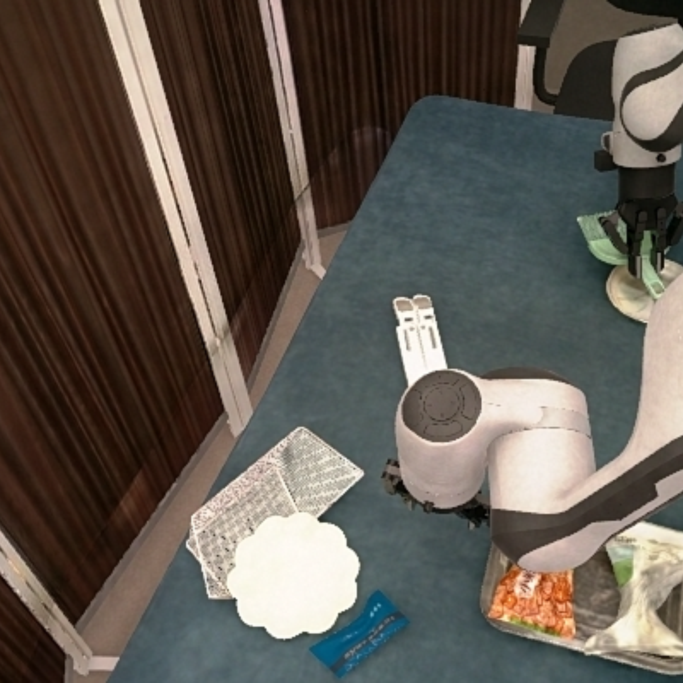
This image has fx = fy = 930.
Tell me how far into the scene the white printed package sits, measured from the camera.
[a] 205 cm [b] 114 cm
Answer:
b
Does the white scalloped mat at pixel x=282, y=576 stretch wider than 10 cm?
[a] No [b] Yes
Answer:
b
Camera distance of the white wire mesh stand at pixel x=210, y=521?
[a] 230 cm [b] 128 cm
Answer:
b
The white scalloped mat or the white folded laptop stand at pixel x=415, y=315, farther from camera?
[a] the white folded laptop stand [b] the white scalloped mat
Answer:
a
